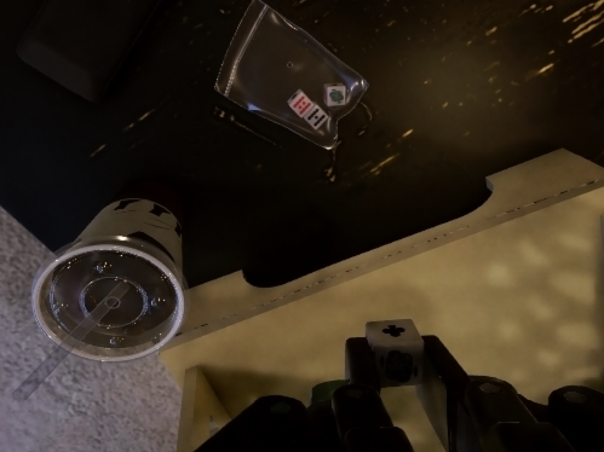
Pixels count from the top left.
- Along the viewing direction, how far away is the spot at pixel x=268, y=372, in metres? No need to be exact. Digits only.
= 0.45
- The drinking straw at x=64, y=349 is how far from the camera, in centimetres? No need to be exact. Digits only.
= 28
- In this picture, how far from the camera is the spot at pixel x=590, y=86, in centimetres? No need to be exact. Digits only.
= 46
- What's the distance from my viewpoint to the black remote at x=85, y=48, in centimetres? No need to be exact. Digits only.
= 37
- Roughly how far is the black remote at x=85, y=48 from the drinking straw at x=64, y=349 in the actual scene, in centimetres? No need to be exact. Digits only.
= 22
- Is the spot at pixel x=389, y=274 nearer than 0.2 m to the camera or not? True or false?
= False
